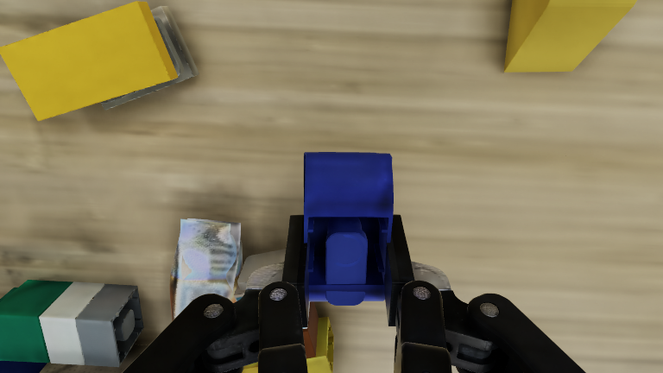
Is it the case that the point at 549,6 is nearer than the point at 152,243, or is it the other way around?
the point at 549,6

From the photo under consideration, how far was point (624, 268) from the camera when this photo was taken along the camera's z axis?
241mm

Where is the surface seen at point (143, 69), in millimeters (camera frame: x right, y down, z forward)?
(-78, -48, 176)

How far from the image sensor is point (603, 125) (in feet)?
0.691

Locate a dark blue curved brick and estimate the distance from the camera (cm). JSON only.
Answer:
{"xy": [362, 214], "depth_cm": 14.6}

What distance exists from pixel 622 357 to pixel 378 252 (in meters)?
0.209

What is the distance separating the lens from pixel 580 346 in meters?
0.263

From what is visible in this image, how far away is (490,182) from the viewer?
22.3 cm

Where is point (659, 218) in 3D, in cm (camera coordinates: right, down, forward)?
(17.7, 1.7, 22.9)

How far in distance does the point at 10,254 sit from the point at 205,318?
196 mm

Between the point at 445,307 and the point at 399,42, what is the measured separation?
0.124 meters

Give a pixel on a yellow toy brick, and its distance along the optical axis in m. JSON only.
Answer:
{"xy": [60, 53], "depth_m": 0.174}

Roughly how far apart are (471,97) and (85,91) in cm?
17.4

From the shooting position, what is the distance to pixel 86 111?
0.213 metres

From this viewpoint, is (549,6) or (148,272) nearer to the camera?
(549,6)

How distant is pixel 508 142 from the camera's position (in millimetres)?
215

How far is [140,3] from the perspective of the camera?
168 millimetres

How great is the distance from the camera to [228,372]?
130 millimetres

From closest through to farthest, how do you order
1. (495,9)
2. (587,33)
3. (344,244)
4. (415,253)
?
(344,244) → (587,33) → (495,9) → (415,253)
